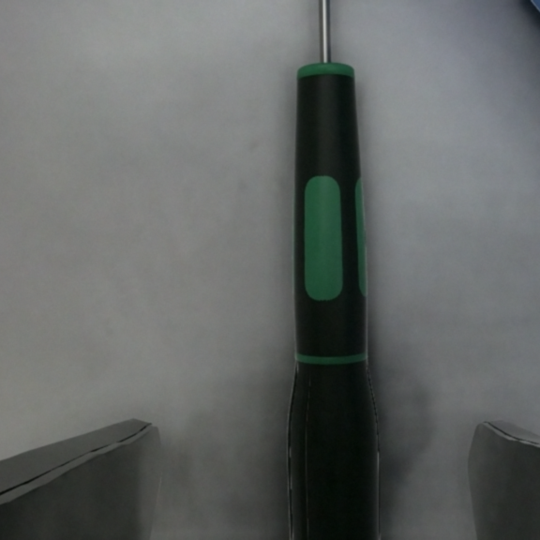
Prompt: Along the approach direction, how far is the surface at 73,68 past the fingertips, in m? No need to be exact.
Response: Around 0.05 m forward.

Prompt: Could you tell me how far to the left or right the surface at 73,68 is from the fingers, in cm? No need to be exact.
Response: Just about 4 cm to the left.

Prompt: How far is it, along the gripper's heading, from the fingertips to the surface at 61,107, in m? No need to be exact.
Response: About 0.04 m along the axis.

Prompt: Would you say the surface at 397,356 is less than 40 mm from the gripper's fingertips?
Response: Yes

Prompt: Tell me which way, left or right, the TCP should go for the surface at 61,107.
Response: Left, I think.

